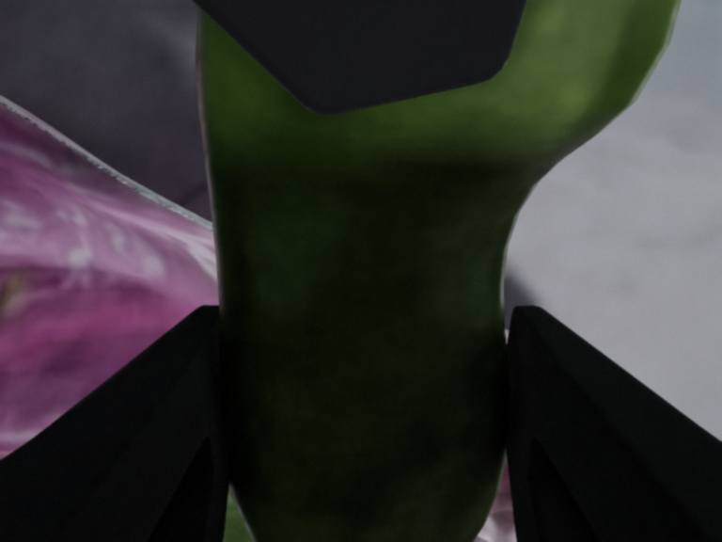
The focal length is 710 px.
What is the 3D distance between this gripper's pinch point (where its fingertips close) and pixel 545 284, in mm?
258

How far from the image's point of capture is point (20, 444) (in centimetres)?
19.9

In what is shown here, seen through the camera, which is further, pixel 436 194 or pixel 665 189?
pixel 665 189

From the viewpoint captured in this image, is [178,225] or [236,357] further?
[178,225]

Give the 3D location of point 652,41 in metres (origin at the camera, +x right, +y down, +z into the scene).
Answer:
(0.020, -0.016, 0.050)

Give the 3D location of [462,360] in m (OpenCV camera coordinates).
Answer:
(0.010, 0.009, 0.073)

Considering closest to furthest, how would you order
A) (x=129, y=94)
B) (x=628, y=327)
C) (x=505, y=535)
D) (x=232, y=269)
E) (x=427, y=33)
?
(x=427, y=33), (x=232, y=269), (x=505, y=535), (x=129, y=94), (x=628, y=327)

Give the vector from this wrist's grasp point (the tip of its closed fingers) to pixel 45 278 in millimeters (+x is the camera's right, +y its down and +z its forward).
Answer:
(-108, -6, 156)

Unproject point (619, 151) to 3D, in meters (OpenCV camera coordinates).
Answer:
(0.117, -0.054, 0.322)

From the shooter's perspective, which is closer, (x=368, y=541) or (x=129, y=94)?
(x=368, y=541)

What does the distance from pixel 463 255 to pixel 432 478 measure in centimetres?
2.8

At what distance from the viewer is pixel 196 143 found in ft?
1.018

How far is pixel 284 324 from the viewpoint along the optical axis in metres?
0.068

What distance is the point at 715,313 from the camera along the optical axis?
13.19 inches

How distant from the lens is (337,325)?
6.7 cm

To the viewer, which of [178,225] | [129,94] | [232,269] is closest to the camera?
[232,269]

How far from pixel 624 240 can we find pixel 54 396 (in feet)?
0.811

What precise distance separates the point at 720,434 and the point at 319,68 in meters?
0.357

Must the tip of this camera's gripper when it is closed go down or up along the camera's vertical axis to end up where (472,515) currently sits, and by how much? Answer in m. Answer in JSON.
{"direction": "down", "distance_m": 0.021}

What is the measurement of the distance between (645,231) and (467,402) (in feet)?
0.922

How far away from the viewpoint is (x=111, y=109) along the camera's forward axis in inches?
12.05

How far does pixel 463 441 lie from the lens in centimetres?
7.8

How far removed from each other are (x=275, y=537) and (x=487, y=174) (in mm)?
49

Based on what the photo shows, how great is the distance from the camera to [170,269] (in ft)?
0.790

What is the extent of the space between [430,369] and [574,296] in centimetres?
27.4

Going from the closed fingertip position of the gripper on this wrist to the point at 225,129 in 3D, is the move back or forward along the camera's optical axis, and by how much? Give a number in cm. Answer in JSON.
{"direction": "back", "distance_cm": 2.6}

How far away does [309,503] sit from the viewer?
0.263 feet
